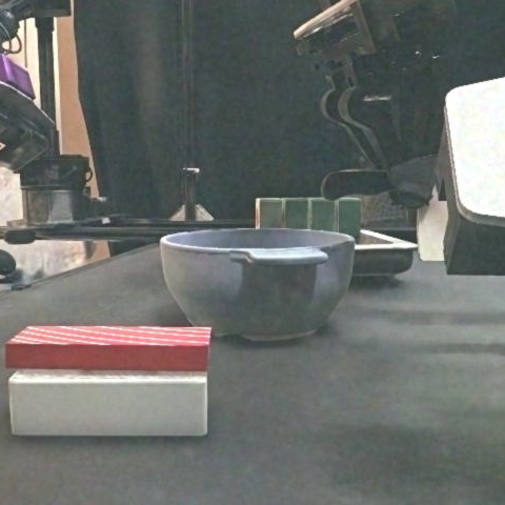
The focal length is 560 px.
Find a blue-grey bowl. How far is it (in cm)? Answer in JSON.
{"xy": [200, 276], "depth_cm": 30.4}
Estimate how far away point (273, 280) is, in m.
0.29
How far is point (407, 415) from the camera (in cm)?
21.5
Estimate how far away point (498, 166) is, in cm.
12.5
